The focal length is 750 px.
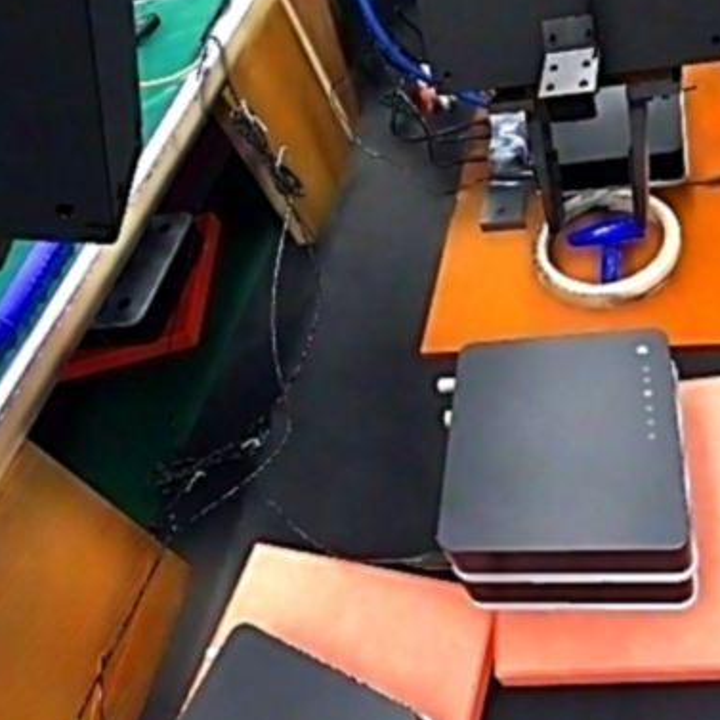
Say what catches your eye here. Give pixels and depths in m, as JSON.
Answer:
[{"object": "white tape roll", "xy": [659, 268], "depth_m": 0.434}]

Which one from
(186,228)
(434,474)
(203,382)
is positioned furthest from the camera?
(186,228)

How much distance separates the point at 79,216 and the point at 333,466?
30.8 centimetres

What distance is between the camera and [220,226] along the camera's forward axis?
663 mm

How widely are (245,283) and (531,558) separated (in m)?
0.36

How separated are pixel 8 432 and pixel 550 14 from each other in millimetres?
311

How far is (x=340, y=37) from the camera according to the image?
0.65 m

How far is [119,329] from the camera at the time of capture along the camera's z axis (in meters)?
0.57

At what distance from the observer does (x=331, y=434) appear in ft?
1.59

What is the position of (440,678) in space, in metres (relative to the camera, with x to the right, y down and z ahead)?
(0.039, 0.142, 0.361)

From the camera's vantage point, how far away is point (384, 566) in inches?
16.56

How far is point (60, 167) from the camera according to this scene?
17.1 centimetres

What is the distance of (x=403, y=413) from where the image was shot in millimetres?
473

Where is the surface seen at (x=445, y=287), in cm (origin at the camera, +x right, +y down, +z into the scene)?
(6.0, -5.1, 51.0)

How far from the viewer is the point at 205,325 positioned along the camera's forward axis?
592mm

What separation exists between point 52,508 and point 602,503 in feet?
0.81

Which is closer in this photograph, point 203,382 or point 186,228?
point 203,382
